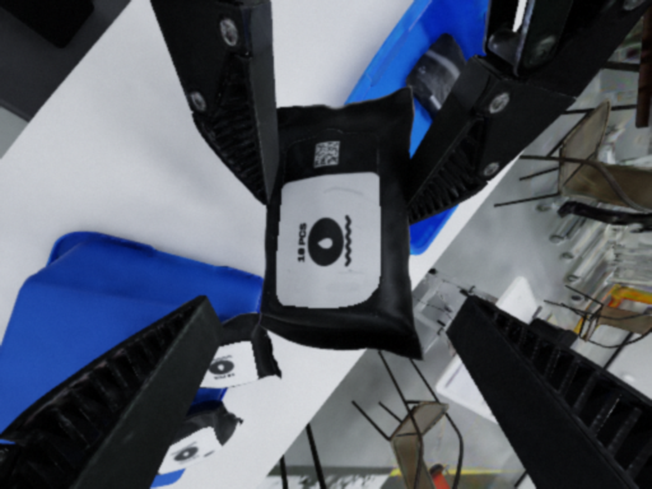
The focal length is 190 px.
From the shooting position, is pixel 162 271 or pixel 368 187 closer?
pixel 368 187

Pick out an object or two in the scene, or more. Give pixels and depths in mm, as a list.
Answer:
- table (516,301): 802 mm
- chair (434,409): 1430 mm
- black packet (354,297): 86 mm

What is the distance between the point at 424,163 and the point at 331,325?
0.286 ft

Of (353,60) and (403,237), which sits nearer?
(403,237)

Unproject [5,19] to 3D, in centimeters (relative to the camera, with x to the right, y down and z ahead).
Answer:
(-75.6, -53.1, 44.5)

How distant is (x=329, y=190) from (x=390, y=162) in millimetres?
32

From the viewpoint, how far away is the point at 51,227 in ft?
0.672

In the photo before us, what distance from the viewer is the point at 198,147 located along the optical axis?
0.759 feet

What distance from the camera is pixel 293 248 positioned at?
3.77 inches

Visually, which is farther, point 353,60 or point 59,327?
point 353,60

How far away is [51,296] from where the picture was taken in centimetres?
16.0

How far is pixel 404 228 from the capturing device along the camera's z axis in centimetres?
9.2

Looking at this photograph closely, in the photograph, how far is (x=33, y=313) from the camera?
0.159m

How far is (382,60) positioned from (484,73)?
0.741ft

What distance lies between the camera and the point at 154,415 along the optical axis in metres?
0.052

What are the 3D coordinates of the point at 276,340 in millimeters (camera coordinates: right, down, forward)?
(-91, 179, 351)

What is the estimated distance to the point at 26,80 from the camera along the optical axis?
478mm

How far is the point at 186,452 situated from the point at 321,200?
0.325 meters
